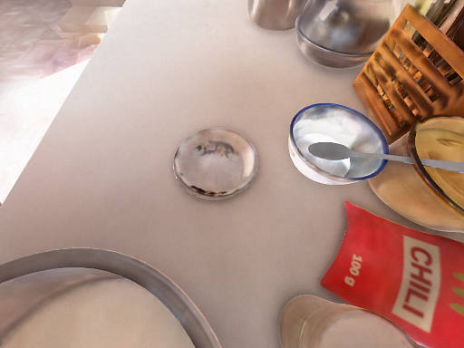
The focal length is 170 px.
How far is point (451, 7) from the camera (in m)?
0.191
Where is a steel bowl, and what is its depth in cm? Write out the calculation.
Position in the image: (316, 53)
Edges: (297, 42), (360, 65)
Size in pixels = √((360 − 297)² + (65 − 42)²) = 67 px
True size ≈ 12.6 cm
Distance from the camera = focal length × true size / size in pixels = 170 × 12.6 / 67 = 32.0 cm
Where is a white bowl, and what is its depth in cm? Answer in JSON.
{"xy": [361, 133], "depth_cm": 21.2}
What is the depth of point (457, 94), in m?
0.178
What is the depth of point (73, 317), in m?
0.146
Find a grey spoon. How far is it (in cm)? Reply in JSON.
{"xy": [318, 149], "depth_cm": 22.0}
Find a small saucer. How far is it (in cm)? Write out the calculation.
Position in the image: (210, 173)
Edges: (173, 163), (257, 163)
Size in pixels = 257 − 173 = 84 px
True size ≈ 10.9 cm
Distance from the camera = focal length × true size / size in pixels = 170 × 10.9 / 84 = 22.1 cm
